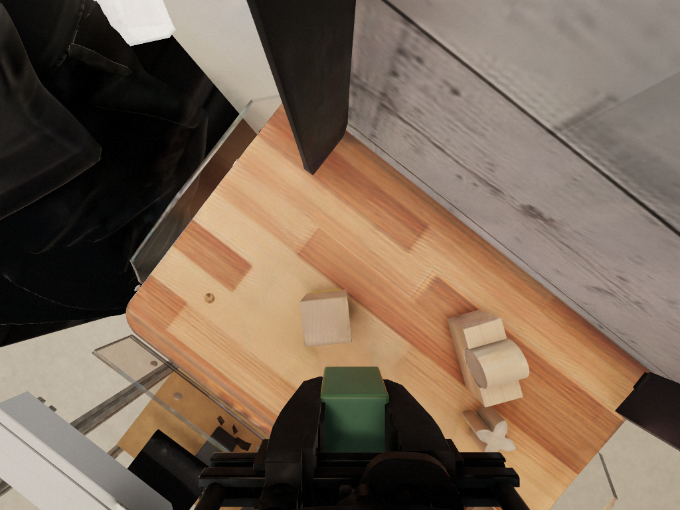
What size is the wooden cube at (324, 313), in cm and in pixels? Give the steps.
True size ≈ 3.6 cm
Edge pixels: (322, 292), (328, 344)
Apparent size = sqrt((328 - 322)^2 + (344 - 292)^2) = 52 px
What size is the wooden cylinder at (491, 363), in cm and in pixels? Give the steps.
True size ≈ 3.9 cm
Edge pixels: (470, 370), (523, 355)
Apparent size = sqrt((523 - 470)^2 + (370 - 355)^2) = 55 px
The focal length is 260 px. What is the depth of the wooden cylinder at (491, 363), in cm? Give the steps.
Depth = focal length * true size / apparent size = 260 * 3.9 / 55 = 18.4 cm
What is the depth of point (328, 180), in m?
0.22
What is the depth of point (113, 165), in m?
0.24
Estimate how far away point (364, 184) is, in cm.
21.6
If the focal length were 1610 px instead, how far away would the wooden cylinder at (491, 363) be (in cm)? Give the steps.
Depth = focal length * true size / apparent size = 1610 * 3.9 / 55 = 114.2 cm
